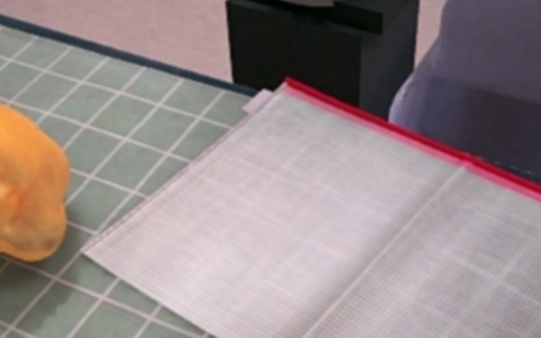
- proximity winner the point at <336, 104> vs the mesh zipper bag at <405, 301>: The mesh zipper bag at <405, 301>
- the orange toy at <10, 170> distance from viewpoint: 569mm
- depth reading for the point at <525, 181>: 672mm
- range to the point at <355, 76>: 862mm
